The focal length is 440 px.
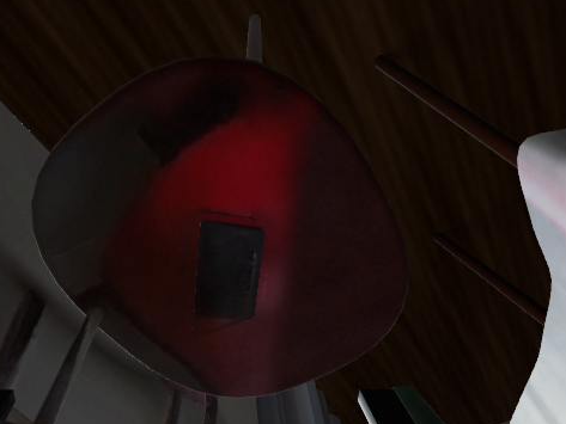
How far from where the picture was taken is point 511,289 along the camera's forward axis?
2.792 ft

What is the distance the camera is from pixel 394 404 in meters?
0.092

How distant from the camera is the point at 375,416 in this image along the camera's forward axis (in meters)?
0.087

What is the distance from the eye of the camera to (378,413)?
8.8 centimetres

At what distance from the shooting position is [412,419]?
0.087 m

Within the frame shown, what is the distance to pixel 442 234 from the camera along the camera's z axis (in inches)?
44.11

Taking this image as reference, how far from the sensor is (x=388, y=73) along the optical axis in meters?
0.881

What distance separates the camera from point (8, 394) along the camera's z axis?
8.3cm
